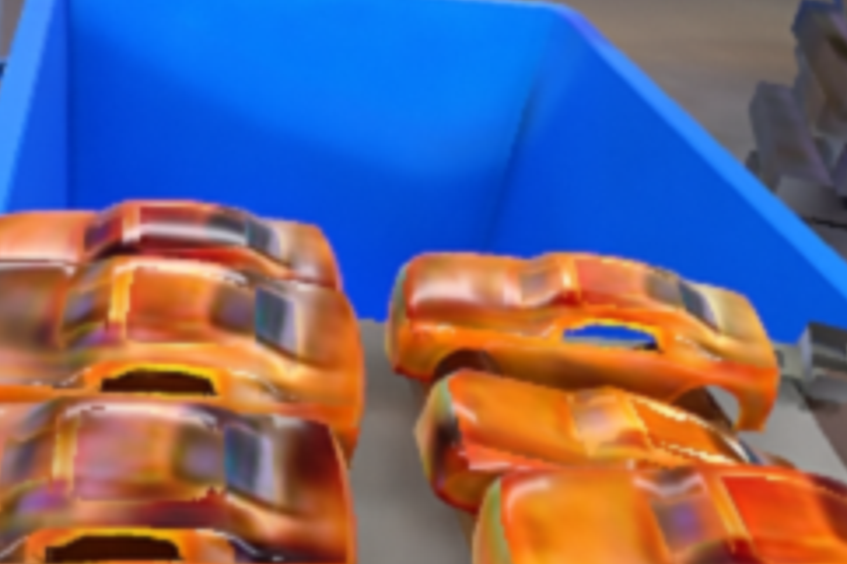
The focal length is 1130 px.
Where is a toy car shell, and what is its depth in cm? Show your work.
Pixel: (523, 317)
Edge pixels: (392, 299), (776, 358)
Apparent size = √((776 − 392)² + (358 − 299)²) = 389 px
Real size ≈ 12.1 cm
Distance from the camera = focal length × real size / apparent size = 1130 × 12.1 / 389 = 35.1 cm
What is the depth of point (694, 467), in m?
0.288
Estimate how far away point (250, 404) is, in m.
0.293
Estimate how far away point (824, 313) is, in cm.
56.1
